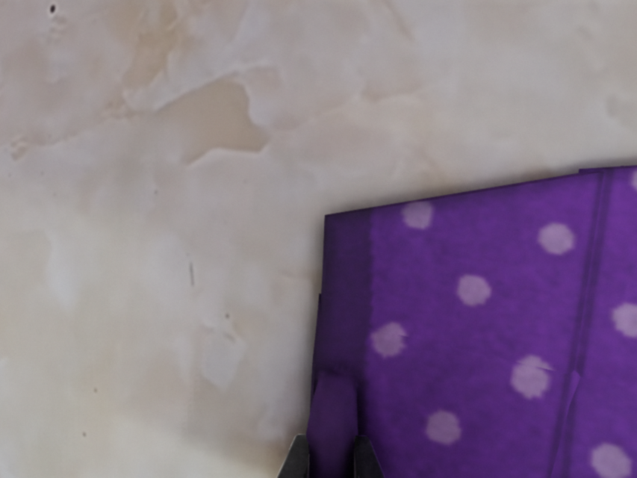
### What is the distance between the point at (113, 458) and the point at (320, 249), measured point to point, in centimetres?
Estimated: 9.6 cm.

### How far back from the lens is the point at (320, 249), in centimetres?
It's about 10.9 cm away.

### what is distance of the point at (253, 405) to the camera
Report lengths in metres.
That's 0.108 m.

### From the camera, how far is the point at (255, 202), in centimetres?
11.4 cm from the camera.

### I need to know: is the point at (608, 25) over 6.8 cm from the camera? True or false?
true

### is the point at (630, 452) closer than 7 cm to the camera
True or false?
false

